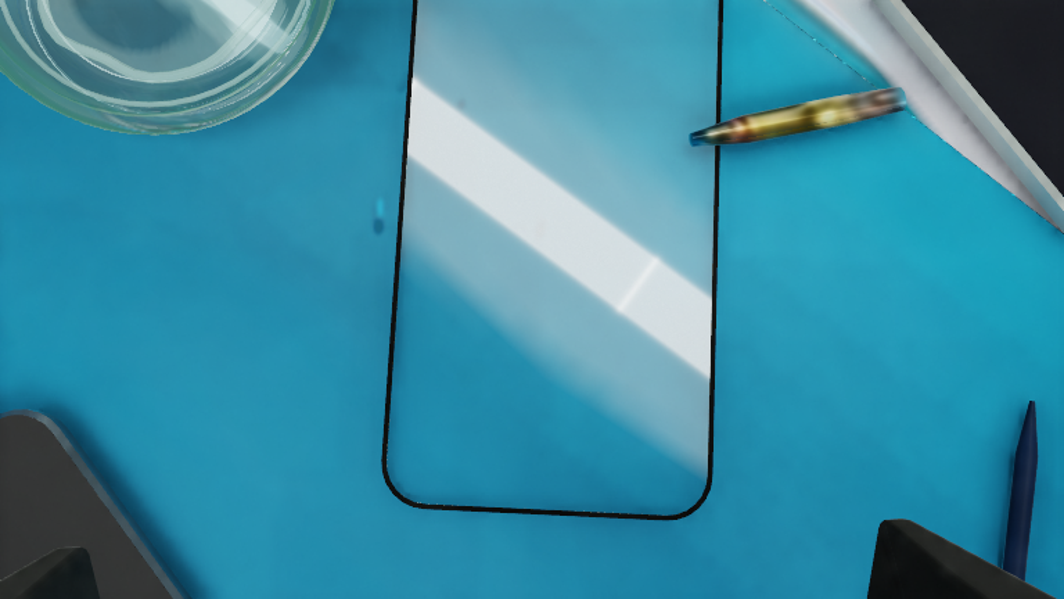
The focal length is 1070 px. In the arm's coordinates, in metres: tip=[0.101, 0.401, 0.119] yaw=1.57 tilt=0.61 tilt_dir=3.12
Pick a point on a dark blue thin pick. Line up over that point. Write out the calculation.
Dark blue thin pick: at (1024, 504)
Where the gripper would land: (486, 519)
Gap right in the image: about 0.116 m
Gap up in the image: about 0.001 m
Image right, in the arm's axes = (cos(yaw), sin(yaw)) = (cos(1.57), sin(1.57)) = (0.001, 1.000)
Image up, in the arm's axes = (-sin(yaw), cos(yaw)) = (-1.000, 0.001)
Move = gap right * image right + gap up * image up = 0.116 * (0.001, 1.000) + 0.001 * (-1.000, 0.001) = (-0.001, 0.116) m
New position = tip + move = (0.101, 0.401) + (-0.001, 0.116) = (0.100, 0.517) m
Distance to move = sqrt((-0.001)^2 + 0.116^2) = 0.116 m
Lined up before the move (within 0.02 m)? 0.116 >= 0.02, so no
